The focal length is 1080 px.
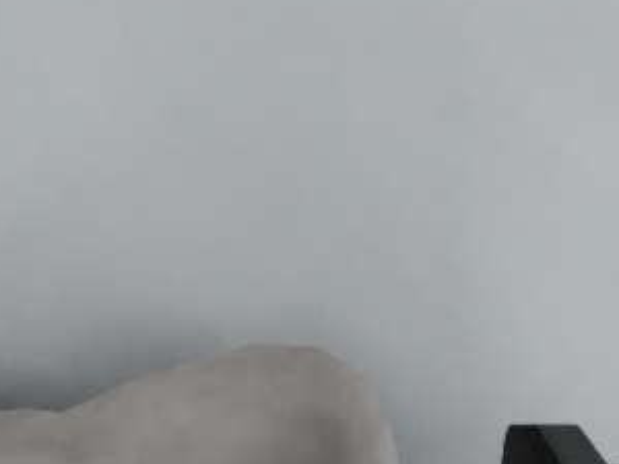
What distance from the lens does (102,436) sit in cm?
12.8

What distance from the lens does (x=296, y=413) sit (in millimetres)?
127

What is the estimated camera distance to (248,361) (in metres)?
0.13

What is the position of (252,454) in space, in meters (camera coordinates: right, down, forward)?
(-0.007, 0.025, 0.123)

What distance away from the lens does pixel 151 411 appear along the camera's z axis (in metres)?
0.13

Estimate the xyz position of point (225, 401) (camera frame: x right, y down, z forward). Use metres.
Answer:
(-0.010, 0.020, 0.127)

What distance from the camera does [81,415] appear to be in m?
0.13

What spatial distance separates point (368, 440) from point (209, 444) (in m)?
0.03

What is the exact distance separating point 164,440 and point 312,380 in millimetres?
20

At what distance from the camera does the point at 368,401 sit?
0.14m

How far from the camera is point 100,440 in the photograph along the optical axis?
12.6cm

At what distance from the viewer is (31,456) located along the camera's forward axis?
0.402ft

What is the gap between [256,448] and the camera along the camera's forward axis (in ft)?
0.40

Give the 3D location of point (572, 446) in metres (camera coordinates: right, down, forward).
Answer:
(0.024, 0.020, 0.110)
